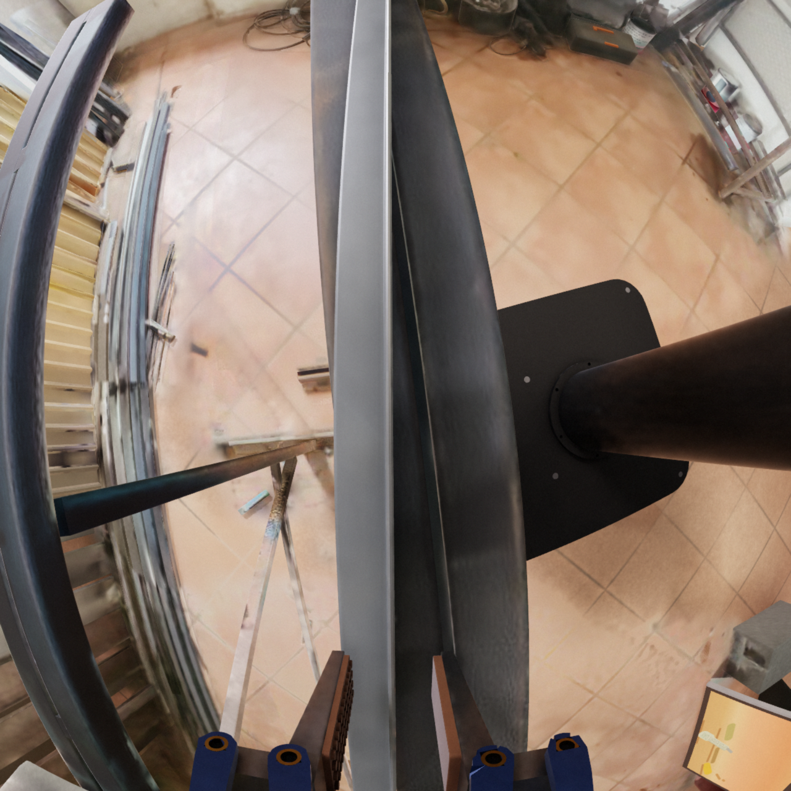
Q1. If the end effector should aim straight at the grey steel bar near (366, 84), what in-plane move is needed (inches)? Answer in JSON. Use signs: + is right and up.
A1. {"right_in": -0.5, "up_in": 10.1}

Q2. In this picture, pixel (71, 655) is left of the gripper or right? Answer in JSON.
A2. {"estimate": "left"}

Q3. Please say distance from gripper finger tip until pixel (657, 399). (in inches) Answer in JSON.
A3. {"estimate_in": 17.0}

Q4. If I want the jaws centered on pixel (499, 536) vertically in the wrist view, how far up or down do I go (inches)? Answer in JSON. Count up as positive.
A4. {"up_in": 2.0}

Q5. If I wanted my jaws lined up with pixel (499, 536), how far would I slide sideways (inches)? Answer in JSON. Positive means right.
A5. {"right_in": 1.6}

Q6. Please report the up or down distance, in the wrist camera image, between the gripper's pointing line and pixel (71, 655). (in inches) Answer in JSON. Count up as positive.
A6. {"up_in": -2.0}

